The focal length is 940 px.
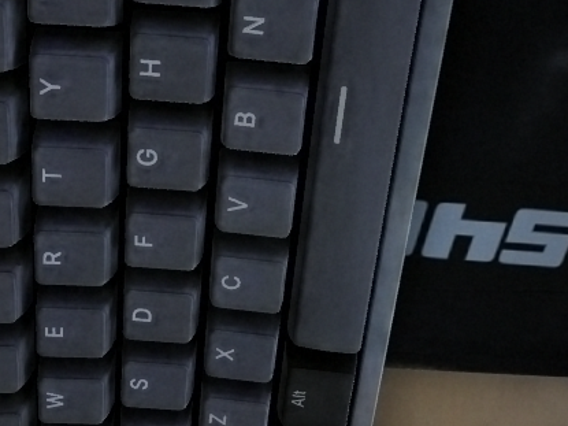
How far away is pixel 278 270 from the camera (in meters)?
0.202

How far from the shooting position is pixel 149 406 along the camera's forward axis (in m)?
0.217

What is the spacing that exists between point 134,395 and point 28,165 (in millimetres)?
59

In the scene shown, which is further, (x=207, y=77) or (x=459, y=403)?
(x=459, y=403)

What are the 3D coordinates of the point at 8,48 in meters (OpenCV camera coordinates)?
(-0.052, -0.031, 0.175)

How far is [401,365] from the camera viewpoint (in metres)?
0.250

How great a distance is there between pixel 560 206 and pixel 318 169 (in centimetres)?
7.0

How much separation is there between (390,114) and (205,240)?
0.055 metres

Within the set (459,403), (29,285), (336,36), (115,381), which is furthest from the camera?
(459,403)

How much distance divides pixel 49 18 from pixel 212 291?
6.8cm

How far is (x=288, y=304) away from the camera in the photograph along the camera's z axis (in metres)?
0.227

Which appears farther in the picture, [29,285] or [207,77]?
[29,285]

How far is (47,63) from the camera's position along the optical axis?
6.94 inches

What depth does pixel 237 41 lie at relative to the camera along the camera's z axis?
17.9 centimetres

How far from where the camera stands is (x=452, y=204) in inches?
9.01

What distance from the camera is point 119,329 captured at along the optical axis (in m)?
0.226

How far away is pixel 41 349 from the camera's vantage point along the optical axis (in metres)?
0.206

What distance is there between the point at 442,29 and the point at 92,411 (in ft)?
0.378

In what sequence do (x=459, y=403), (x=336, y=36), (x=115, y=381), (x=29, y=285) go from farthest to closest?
(x=459, y=403), (x=115, y=381), (x=29, y=285), (x=336, y=36)

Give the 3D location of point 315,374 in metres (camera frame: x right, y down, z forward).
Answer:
(0.007, 0.037, 0.217)

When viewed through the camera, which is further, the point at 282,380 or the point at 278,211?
the point at 282,380

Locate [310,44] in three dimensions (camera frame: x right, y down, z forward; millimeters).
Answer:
(5, -32, 179)

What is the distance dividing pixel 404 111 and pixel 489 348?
80 mm
